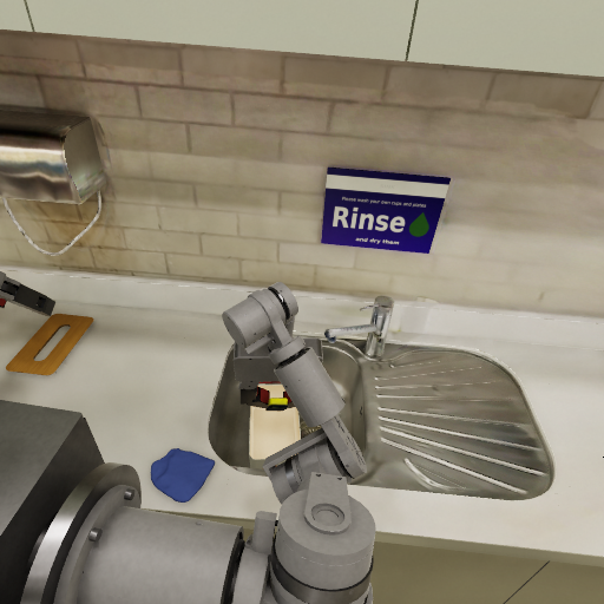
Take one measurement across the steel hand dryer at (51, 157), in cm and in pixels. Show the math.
True span ≈ 19.1 cm
Edges: (48, 201), (55, 114)
Span in pixels = √((55 - 48)² + (201 - 114)²) = 87 px
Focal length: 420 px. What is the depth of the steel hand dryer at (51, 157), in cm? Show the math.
Depth = focal length × true span / span in pixels = 420 × 19.1 / 87 = 92.2 cm
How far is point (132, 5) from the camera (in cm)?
46.2
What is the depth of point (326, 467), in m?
0.645
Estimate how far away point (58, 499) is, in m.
0.380
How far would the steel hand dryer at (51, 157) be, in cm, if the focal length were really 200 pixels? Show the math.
Depth = focal length × true span / span in pixels = 200 × 19.1 / 87 = 43.9 cm
